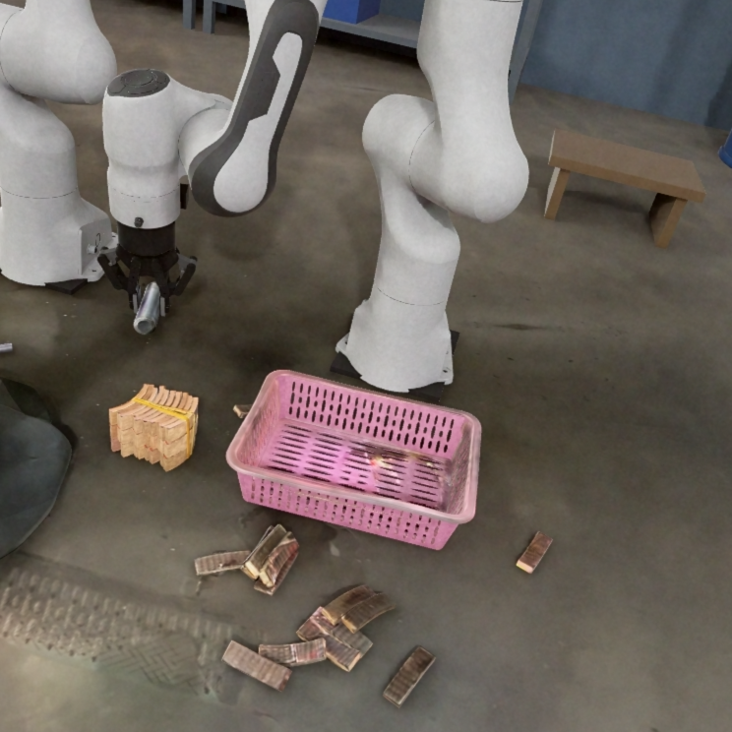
Need to know if the brown slab at <351, 656> is further from the camera than the reddish-brown block at <523, 562>.
no
Is the camera more than 1000 millimetres away from the low stool at <568, 152>?
yes
the pink plastic basket at <279, 392> vs point <569, 190>, which is further away
point <569, 190>
Point <76, 274> nearer to the lens than point <686, 327>?
yes
Depth ordering question: point <445, 35> in front of point <647, 519> relative to the camera?
yes
Let me know the depth of point <393, 579>.
780 millimetres
